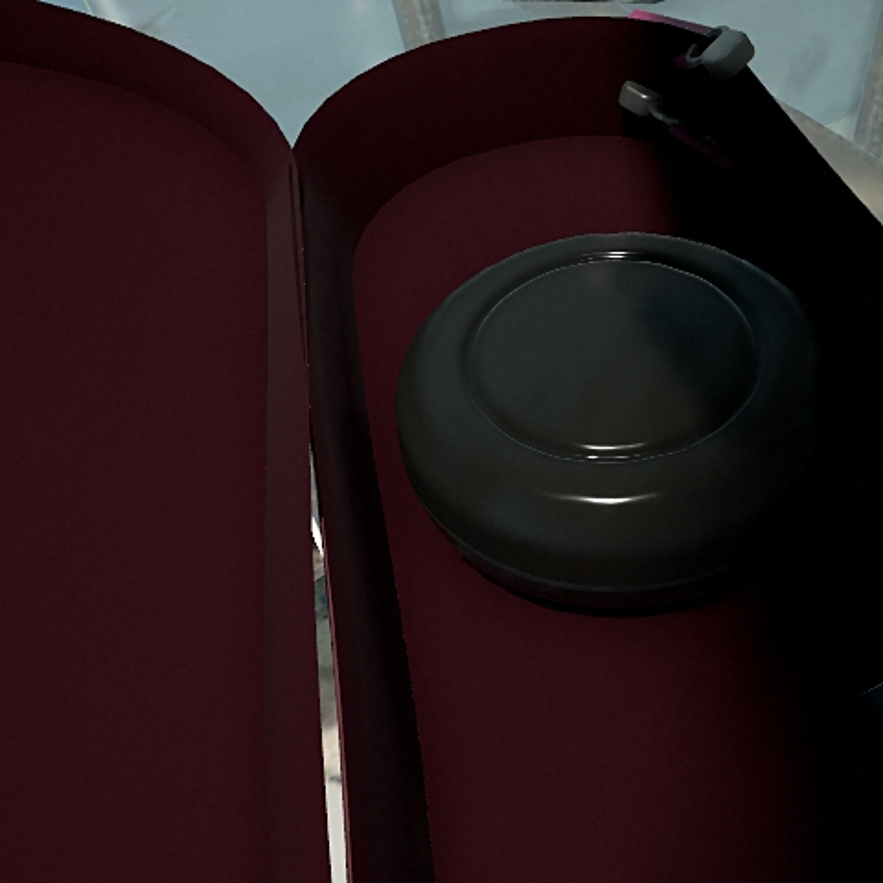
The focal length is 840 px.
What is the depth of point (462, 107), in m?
0.187
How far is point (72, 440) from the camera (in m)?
0.118
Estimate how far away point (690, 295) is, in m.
0.120
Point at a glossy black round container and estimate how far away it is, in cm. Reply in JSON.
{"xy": [521, 412], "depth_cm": 10.9}
